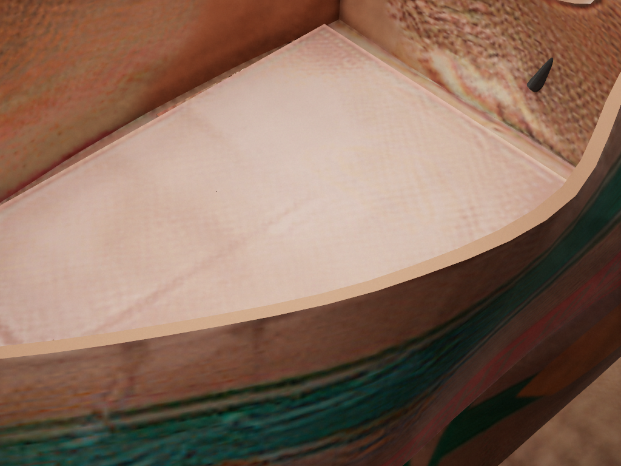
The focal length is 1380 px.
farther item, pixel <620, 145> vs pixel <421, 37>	pixel <421, 37>
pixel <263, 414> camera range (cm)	35.9
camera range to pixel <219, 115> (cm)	75.4
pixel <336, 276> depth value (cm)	67.0
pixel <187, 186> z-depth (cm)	71.4
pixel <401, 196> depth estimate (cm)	71.0
